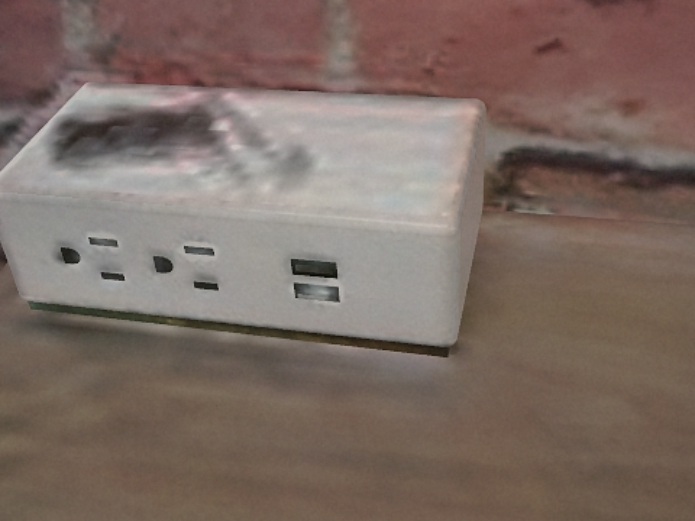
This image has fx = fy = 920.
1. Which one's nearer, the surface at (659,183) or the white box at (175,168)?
The white box at (175,168).
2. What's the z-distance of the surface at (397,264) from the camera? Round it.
10 inches.
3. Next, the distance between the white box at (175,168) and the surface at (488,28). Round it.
4 inches.
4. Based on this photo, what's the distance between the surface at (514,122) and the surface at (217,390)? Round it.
6 inches.
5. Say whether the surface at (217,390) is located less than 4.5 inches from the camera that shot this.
Nope.
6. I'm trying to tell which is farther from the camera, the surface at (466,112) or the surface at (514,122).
The surface at (514,122).
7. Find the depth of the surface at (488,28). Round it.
12 inches.
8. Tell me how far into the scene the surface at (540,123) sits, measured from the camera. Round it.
13 inches.
